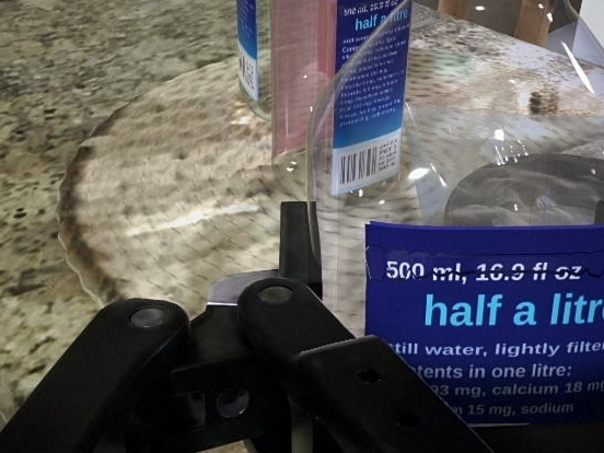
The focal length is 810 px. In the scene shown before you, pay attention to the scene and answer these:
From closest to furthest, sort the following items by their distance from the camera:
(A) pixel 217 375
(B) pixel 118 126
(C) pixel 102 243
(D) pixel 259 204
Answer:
(A) pixel 217 375 < (C) pixel 102 243 < (D) pixel 259 204 < (B) pixel 118 126

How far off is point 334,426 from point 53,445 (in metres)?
0.031

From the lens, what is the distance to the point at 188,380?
0.116 meters

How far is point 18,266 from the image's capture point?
1.326 feet

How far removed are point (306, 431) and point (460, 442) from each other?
0.023 metres

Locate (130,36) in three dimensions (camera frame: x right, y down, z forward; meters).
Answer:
(-0.136, -0.151, 0.642)

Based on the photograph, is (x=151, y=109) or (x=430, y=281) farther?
(x=151, y=109)

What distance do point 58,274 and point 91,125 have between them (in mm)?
152

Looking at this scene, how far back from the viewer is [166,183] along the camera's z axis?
0.459 meters

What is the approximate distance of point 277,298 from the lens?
12.1 cm

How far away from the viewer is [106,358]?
0.350 feet

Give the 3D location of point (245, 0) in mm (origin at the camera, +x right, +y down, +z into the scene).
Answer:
(-33, -133, 475)

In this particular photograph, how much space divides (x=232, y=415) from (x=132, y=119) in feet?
1.386

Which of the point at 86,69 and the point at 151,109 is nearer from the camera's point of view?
the point at 151,109

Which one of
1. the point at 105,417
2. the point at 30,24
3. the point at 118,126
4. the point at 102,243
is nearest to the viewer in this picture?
the point at 105,417

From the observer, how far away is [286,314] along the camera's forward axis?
0.382 ft

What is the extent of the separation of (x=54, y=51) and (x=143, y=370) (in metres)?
0.558

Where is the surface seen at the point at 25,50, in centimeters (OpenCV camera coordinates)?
(-21.0, -13.3, 61.8)

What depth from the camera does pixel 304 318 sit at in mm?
115

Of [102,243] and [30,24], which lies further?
[30,24]

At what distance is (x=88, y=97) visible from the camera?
554 mm

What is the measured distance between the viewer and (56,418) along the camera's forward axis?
0.095m

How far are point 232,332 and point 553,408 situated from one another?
55mm
